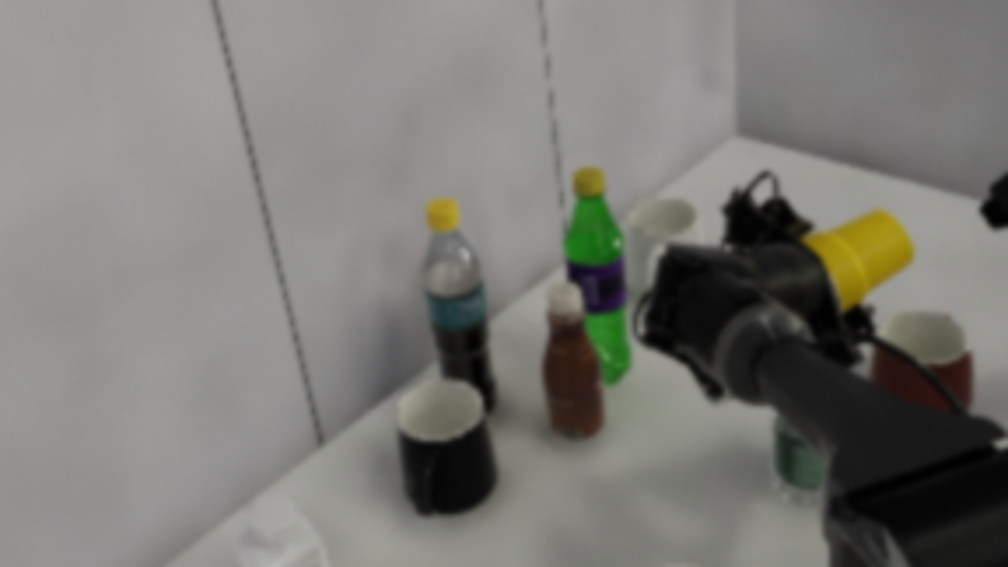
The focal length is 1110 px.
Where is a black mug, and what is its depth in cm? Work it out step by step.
Pixel: (453, 474)
Edge pixels: (439, 381), (454, 513)
Apparent size = sqrt((454 - 439)^2 + (513 - 381)^2) = 133 px
Real size ≈ 12.1 cm
Distance from the camera = focal length * real size / apparent size = 1110 * 12.1 / 133 = 101.0 cm
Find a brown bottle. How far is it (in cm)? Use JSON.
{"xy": [568, 372], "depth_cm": 105.1}
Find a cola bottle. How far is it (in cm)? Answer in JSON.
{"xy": [453, 257], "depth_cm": 105.7}
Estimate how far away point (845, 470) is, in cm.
47.7
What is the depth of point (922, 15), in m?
1.354
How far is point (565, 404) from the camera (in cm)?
106.5
